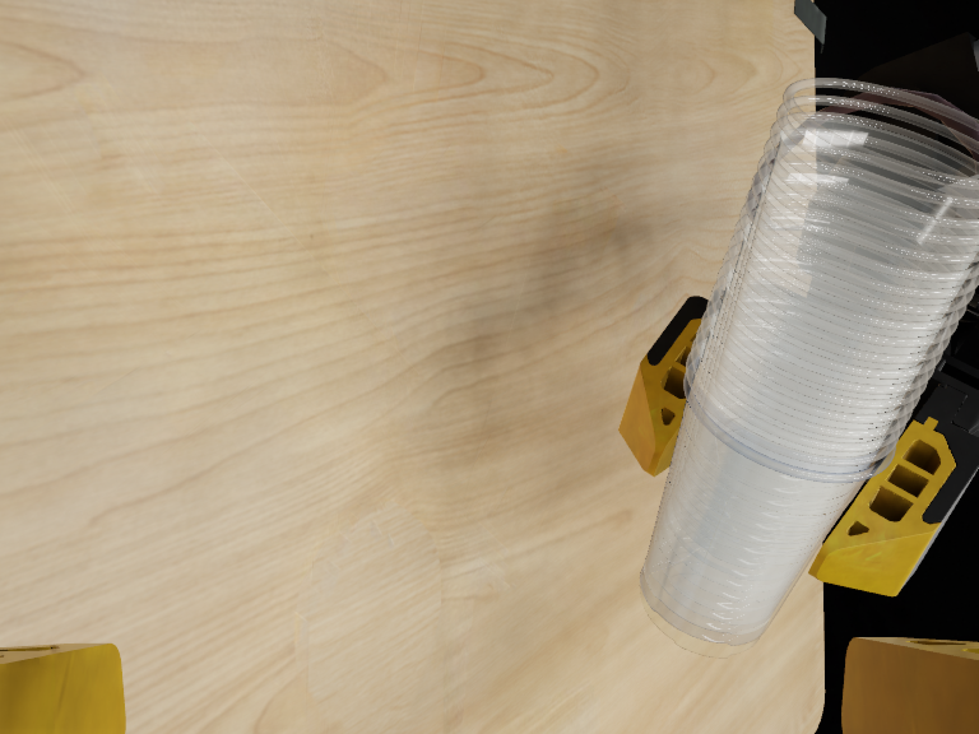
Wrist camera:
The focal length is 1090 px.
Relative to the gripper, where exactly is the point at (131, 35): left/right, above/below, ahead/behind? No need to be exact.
Move the gripper 4 in to the left, 4 in up and 8 in forward.
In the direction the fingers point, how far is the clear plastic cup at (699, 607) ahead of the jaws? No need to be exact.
8 in in the pointing direction.
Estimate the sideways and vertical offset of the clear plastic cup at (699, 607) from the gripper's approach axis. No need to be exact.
To line the gripper up with the clear plastic cup at (699, 607) in its own frame, it should move 3 in to the right and 3 in down.
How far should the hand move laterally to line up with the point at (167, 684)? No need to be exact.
Roughly 4 in to the left for the point at (167, 684).
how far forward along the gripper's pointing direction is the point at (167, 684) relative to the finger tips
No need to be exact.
About 7 in.
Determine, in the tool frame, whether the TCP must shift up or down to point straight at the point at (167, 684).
To aim directly at the point at (167, 684), the end effector must shift, in its own frame, down.
